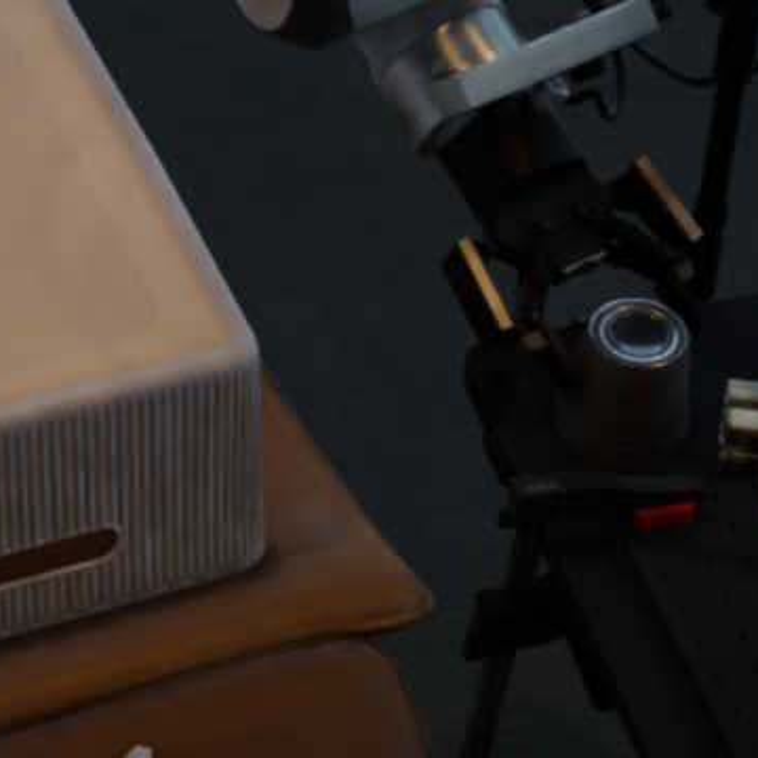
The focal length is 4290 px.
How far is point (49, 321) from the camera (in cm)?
228.2
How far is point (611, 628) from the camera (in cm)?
237.0
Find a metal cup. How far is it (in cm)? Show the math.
Position in the image: (634, 407)
Edge pixels: (619, 465), (624, 299)
Span in pixels = sqrt((624 - 619)^2 + (465 - 299)^2) = 166 px
Actual span ≈ 9.5 cm
Depth = focal length * actual span / span in pixels = 4290 * 9.5 / 166 = 245.5 cm
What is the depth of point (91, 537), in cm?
241.6
